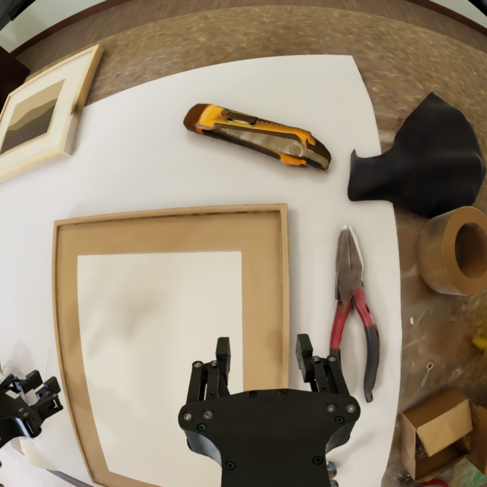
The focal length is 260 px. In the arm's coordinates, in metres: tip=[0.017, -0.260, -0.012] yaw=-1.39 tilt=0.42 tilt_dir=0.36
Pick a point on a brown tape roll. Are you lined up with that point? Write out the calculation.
Brown tape roll: pixel (478, 247)
Spot straight below the gripper: (265, 332)
Offset right in the picture ≈ 0.229 m
Offset up in the picture ≈ 0.068 m
Picture right, in the arm's axes = (cos(yaw), sin(yaw)) = (cos(-1.39), sin(-1.39)) = (0.180, -0.984)
Picture up, in the arm's axes = (-sin(yaw), cos(yaw)) = (0.984, 0.180)
Move = offset right × picture right + offset up × picture up = 0.229 × (0.180, -0.984) + 0.068 × (0.984, 0.180) = (0.108, -0.213) m
Target = tip + move = (0.017, -0.260) + (0.108, -0.213) = (0.125, -0.473) m
Distance to move = √(0.108² + (-0.213)²) = 0.239 m
Lined up (within 0.02 m)? 0.239 ≥ 0.02, so no
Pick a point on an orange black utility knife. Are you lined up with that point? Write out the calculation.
Orange black utility knife: pixel (224, 127)
Spot straight below the gripper: (265, 332)
Offset right in the picture ≈ -0.032 m
Offset up in the picture ≈ 0.197 m
Picture right, in the arm's axes = (cos(yaw), sin(yaw)) = (cos(-1.39), sin(-1.39)) = (0.180, -0.984)
Picture up, in the arm's axes = (-sin(yaw), cos(yaw)) = (0.984, 0.180)
Move = offset right × picture right + offset up × picture up = -0.032 × (0.180, -0.984) + 0.197 × (0.984, 0.180) = (0.188, 0.067) m
Target = tip + move = (0.017, -0.260) + (0.188, 0.067) = (0.205, -0.193) m
Distance to move = √(0.188² + 0.067²) = 0.200 m
Lined up (within 0.02 m)? 0.200 ≥ 0.02, so no
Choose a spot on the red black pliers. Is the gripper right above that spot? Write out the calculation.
Red black pliers: pixel (346, 273)
Spot straight below the gripper: (265, 332)
Offset right in the picture ≈ 0.075 m
Offset up in the picture ≈ 0.050 m
Picture right, in the arm's axes = (cos(yaw), sin(yaw)) = (cos(-1.39), sin(-1.39)) = (0.180, -0.984)
Picture up, in the arm's axes = (-sin(yaw), cos(yaw)) = (0.984, 0.180)
Move = offset right × picture right + offset up × picture up = 0.075 × (0.180, -0.984) + 0.050 × (0.984, 0.180) = (0.063, -0.065) m
Target = tip + move = (0.017, -0.260) + (0.063, -0.065) = (0.080, -0.325) m
Distance to move = √(0.063² + (-0.065)²) = 0.091 m
Lined up (within 0.02 m)? 0.091 ≥ 0.02, so no
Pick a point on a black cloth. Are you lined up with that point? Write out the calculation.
Black cloth: pixel (428, 166)
Spot straight below the gripper: (265, 332)
Offset right in the picture ≈ 0.182 m
Offset up in the picture ≈ 0.156 m
Picture right, in the arm's axes = (cos(yaw), sin(yaw)) = (cos(-1.39), sin(-1.39)) = (0.180, -0.984)
Picture up, in the arm's axes = (-sin(yaw), cos(yaw)) = (0.984, 0.180)
Move = offset right × picture right + offset up × picture up = 0.182 × (0.180, -0.984) + 0.156 × (0.984, 0.180) = (0.186, -0.151) m
Target = tip + move = (0.017, -0.260) + (0.186, -0.151) = (0.203, -0.411) m
Distance to move = √(0.186² + (-0.151)²) = 0.240 m
Lined up (within 0.02 m)? 0.240 ≥ 0.02, so no
